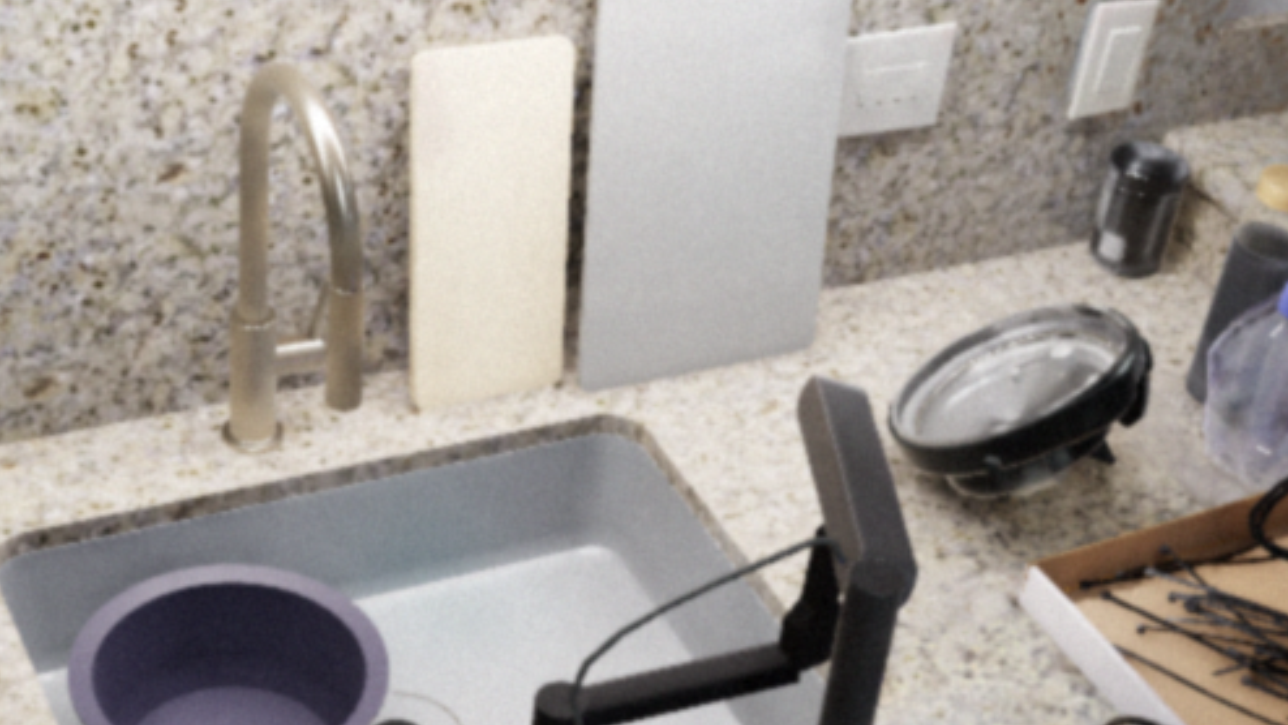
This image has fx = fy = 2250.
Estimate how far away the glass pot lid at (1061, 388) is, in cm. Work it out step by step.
Physical size: about 22.2 cm
Opposite edges: (897, 449), (1152, 356)
Size in the image = sqrt((1152 - 897)^2 + (449 - 356)^2) = 271 px
Depth = focal length * physical size / size in the image = 2250 * 22.2 / 271 = 184.3 cm
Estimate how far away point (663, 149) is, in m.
1.86
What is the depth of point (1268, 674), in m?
1.76
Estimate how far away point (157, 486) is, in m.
1.77
